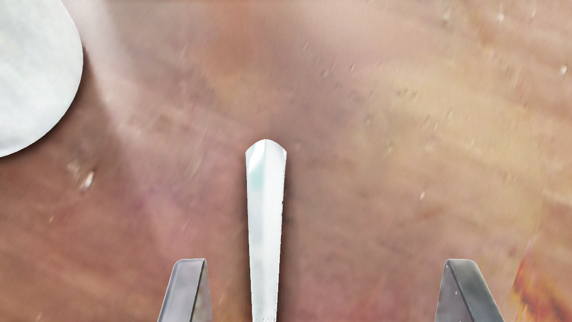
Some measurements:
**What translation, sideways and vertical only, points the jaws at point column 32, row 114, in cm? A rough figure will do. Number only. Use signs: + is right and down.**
(-9, -2)

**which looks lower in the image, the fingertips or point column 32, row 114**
The fingertips

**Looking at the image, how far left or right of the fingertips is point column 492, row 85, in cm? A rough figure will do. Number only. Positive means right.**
6

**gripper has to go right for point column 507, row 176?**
Yes

